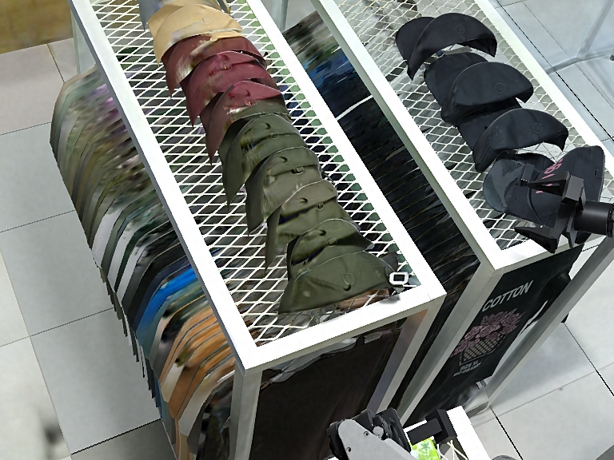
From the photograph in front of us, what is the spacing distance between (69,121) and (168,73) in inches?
16.58

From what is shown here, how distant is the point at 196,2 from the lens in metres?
1.811

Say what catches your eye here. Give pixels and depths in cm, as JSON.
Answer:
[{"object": "olive cap", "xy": [339, 243], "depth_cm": 142.7}, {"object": "black cap", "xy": [456, 28], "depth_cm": 176.6}]

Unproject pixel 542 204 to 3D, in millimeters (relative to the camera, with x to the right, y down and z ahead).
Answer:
(458, -51, 1626)

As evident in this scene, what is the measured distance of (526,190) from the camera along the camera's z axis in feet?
5.453

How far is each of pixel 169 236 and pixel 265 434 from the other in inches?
19.20

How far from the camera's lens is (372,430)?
3.514 feet

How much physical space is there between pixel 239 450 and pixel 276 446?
25.7 cm

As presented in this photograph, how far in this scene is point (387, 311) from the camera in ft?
4.833

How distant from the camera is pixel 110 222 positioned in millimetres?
1878

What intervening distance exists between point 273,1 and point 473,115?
68.4 cm

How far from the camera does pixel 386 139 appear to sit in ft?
6.484

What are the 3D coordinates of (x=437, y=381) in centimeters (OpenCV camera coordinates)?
(32.9, 38.1, 210.2)

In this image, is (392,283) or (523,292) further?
(523,292)

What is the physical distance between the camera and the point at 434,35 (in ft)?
5.761

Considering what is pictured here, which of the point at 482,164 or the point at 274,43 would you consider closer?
the point at 482,164

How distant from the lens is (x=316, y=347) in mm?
1434

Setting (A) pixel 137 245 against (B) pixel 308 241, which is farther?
(A) pixel 137 245
